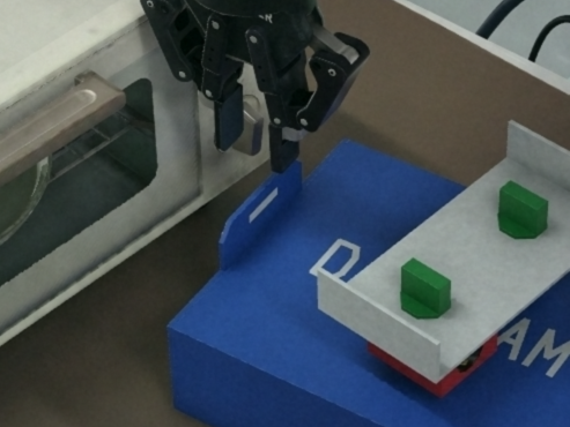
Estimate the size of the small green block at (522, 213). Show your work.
True size ≈ 2.9 cm
Endpoints: (522, 186), (522, 238)
Apparent size = 238 − 186 = 52 px
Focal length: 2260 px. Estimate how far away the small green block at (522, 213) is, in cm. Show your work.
Distance = focal length × true size / apparent size = 2260 × 2.9 / 52 = 126.0 cm
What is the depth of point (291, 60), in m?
1.235
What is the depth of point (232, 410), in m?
1.300
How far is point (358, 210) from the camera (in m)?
1.354
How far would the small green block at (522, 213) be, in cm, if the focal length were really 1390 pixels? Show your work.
Distance = focal length × true size / apparent size = 1390 × 2.9 / 52 = 77.5 cm
